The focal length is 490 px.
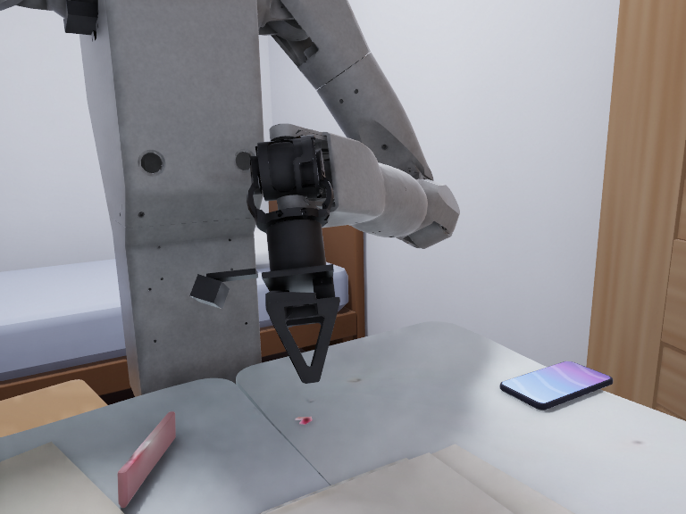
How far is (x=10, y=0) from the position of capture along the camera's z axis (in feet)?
2.010

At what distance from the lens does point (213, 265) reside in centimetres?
73.0

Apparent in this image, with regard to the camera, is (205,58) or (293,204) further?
(205,58)

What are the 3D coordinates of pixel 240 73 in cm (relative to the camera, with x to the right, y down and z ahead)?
(-13.4, -24.1, 64.8)

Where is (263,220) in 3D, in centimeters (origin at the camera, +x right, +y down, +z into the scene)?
(-7.9, -3.6, 49.1)

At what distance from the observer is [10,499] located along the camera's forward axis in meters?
0.438

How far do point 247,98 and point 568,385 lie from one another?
1.805 ft

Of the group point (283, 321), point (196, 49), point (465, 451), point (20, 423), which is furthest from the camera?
point (20, 423)

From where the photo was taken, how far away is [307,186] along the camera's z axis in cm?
50.4

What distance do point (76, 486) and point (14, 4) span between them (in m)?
0.586

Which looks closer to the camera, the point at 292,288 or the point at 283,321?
the point at 283,321

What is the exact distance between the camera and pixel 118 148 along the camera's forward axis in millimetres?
615

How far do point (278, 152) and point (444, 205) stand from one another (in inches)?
15.66

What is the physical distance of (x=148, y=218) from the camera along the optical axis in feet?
2.114

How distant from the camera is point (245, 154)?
0.727 m

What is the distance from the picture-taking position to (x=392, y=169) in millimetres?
688

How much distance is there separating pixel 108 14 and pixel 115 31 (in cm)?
2.0
